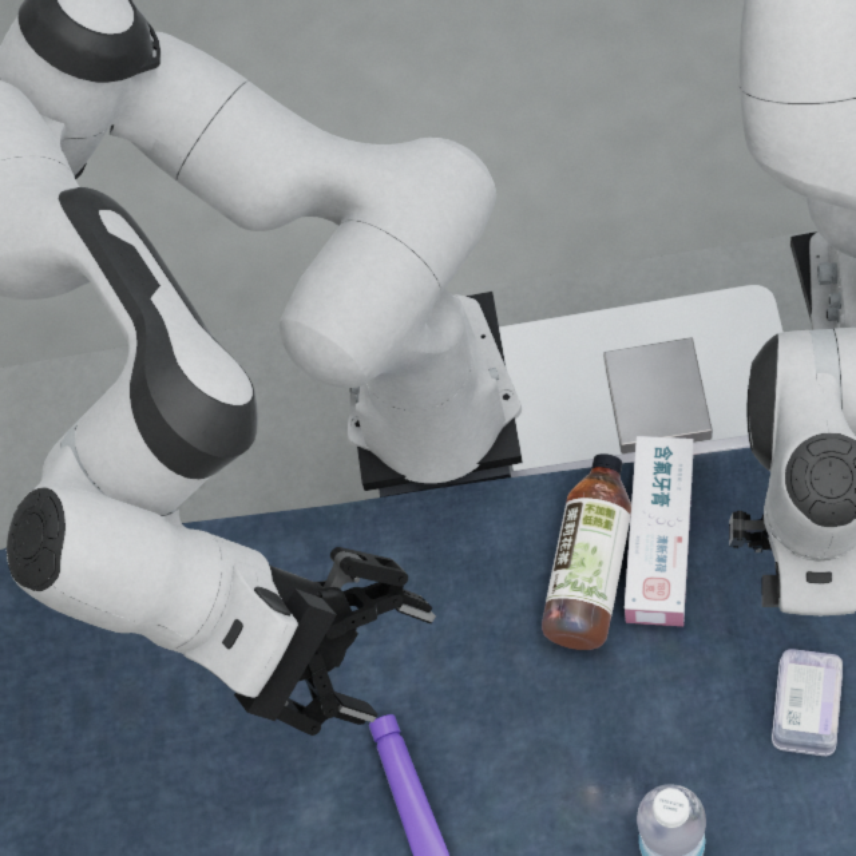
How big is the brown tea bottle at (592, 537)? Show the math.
Actual size ≈ 18.6 cm
Edge pixels: (570, 648), (606, 468)
Size in the image = sqrt((606 - 570)^2 + (648 - 468)^2) = 184 px
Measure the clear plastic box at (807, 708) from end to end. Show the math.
Actual size ≈ 9.6 cm
Edge pixels: (803, 750), (813, 651)
Size in the image = sqrt((813 - 803)^2 + (750 - 651)^2) = 100 px
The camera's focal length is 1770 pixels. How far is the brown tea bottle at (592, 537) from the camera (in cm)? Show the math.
Depth = focal length * actual size / size in the image = 1770 * 18.6 / 184 = 178.9 cm
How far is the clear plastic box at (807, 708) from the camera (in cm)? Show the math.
Depth = focal length * actual size / size in the image = 1770 * 9.6 / 100 = 169.9 cm
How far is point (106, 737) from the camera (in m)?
1.79
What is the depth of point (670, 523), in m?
1.77
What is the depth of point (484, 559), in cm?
182.6
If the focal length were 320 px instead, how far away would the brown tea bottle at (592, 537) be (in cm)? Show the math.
Depth = focal length * actual size / size in the image = 320 * 18.6 / 184 = 32.3 cm
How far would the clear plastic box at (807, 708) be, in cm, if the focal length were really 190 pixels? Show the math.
Depth = focal length * actual size / size in the image = 190 * 9.6 / 100 = 18.2 cm
